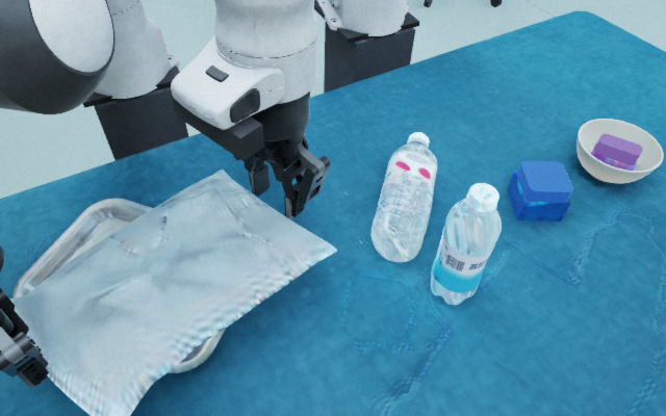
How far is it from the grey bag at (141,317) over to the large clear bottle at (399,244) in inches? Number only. 12.3
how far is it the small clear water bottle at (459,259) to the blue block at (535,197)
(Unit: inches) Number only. 7.9
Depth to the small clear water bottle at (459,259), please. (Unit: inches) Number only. 21.6
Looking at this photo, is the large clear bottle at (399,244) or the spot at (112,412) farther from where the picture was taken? large clear bottle at (399,244)
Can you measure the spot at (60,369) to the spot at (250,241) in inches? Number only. 7.9
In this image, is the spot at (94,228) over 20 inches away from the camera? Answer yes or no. yes
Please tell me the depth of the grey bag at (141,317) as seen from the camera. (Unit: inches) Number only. 17.9
